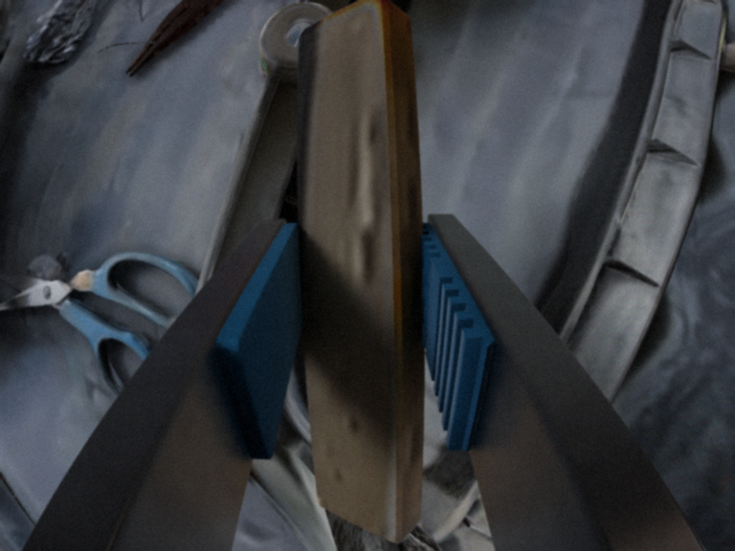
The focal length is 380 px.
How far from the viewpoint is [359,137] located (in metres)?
0.070

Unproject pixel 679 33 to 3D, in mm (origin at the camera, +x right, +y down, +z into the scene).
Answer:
(181, -140, 133)

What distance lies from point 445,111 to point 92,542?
0.186 meters

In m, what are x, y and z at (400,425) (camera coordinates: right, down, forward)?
(0.007, 0.030, 0.071)

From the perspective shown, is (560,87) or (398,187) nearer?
(398,187)

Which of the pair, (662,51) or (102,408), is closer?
(662,51)

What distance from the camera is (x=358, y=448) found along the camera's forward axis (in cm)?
7.7

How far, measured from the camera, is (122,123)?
204 millimetres

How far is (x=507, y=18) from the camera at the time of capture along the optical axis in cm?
15.8

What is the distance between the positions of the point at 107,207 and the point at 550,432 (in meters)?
0.258

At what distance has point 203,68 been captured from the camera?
210 millimetres

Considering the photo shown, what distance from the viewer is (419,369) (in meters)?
0.076

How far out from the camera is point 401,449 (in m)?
0.072

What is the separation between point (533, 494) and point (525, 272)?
0.134 meters

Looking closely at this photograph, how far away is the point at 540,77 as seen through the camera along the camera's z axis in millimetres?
154

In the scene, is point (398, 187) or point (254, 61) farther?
point (254, 61)

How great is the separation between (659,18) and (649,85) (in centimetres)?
5.6
